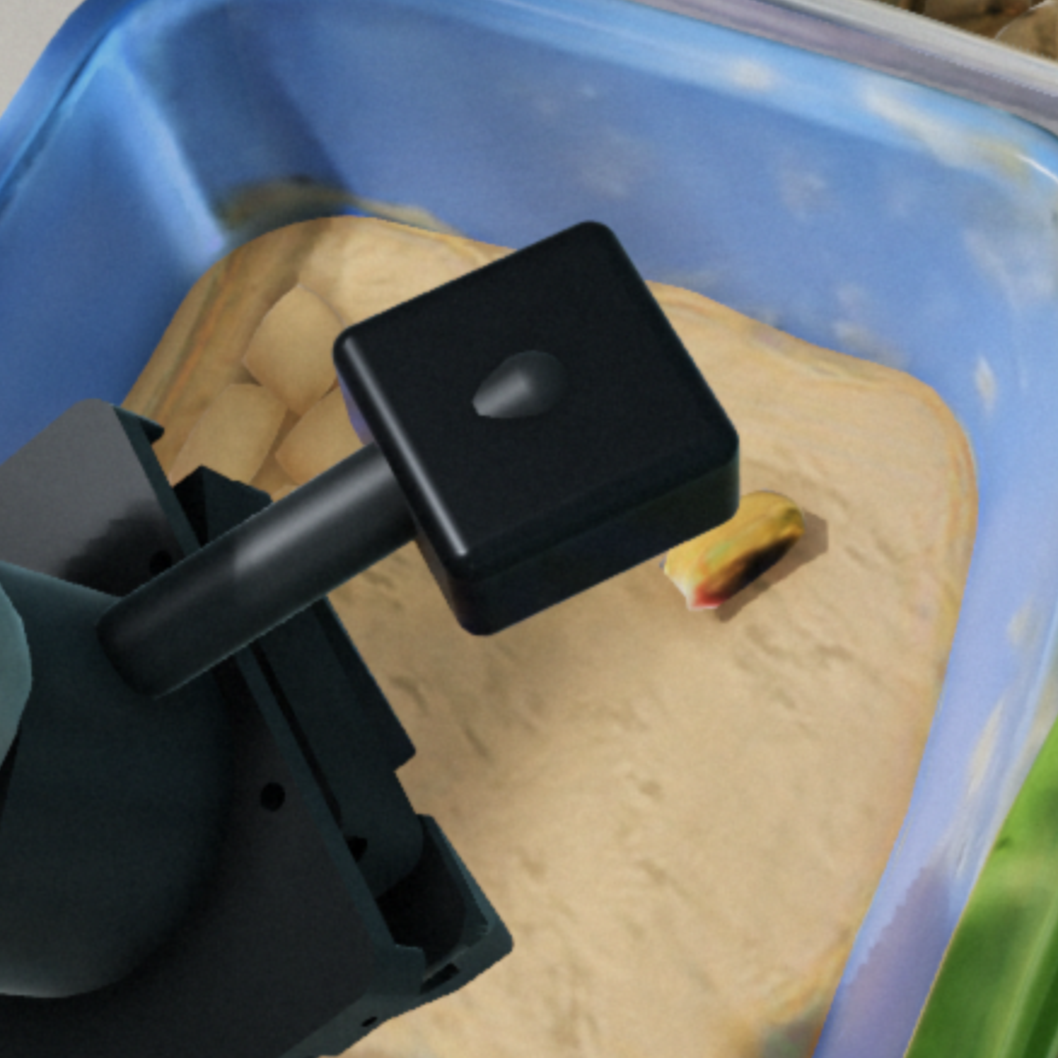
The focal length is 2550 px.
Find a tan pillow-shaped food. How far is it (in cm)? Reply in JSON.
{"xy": [295, 368], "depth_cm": 63.7}
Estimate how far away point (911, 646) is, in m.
0.620
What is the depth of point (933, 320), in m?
0.628
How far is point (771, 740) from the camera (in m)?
0.607
